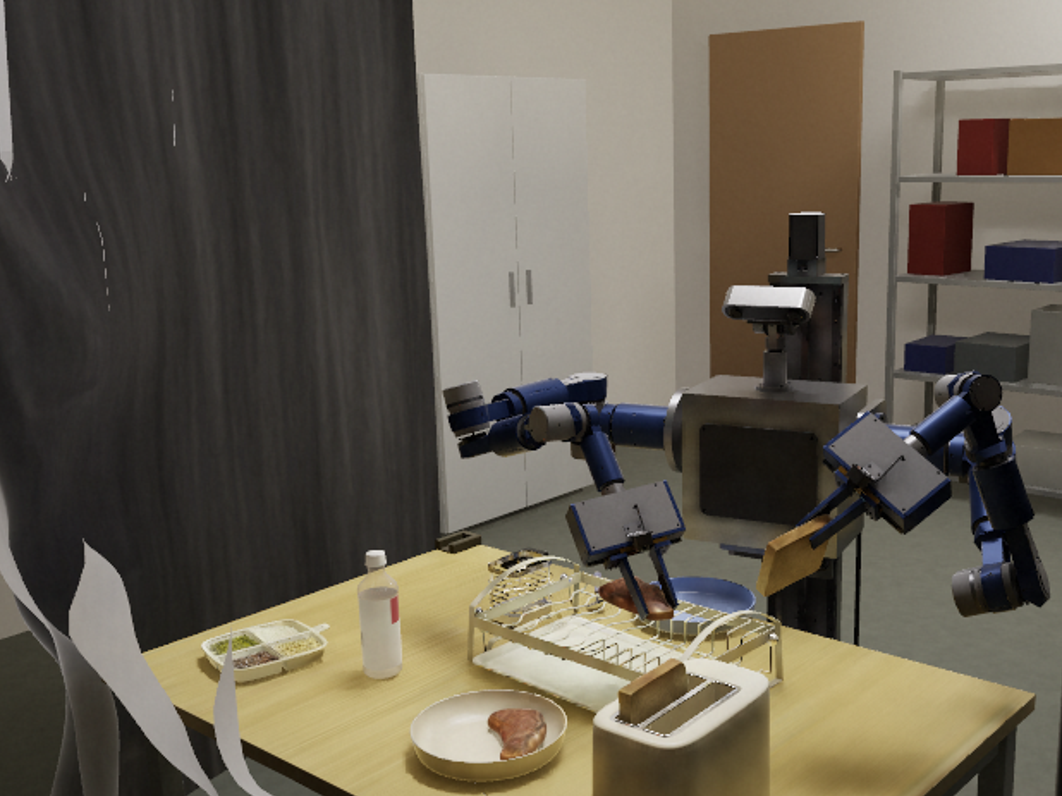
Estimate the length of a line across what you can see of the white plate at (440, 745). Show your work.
Physical size ~ 21.2 cm
Opposite edges: (411, 734), (565, 734)
Apparent size = 565 - 411 = 154 px
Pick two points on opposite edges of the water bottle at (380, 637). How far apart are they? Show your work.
Physical size ~ 17.5 cm
Opposite edges: (376, 567), (383, 678)
Apparent size = sqrt((383 - 376)**2 + (678 - 567)**2) = 111 px
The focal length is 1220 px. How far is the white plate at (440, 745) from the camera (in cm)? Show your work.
Depth = focal length * physical size / apparent size = 1220 * 21.2 / 154 = 167.9 cm
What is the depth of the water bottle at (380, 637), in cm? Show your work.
Depth = focal length * physical size / apparent size = 1220 * 17.5 / 111 = 192.3 cm
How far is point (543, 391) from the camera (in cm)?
215.9
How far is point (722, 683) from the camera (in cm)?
146.1
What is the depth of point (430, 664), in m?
1.93
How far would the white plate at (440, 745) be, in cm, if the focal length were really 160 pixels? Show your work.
Depth = focal length * physical size / apparent size = 160 * 21.2 / 154 = 22.0 cm
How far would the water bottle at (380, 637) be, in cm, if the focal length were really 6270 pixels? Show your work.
Depth = focal length * physical size / apparent size = 6270 * 17.5 / 111 = 988.5 cm
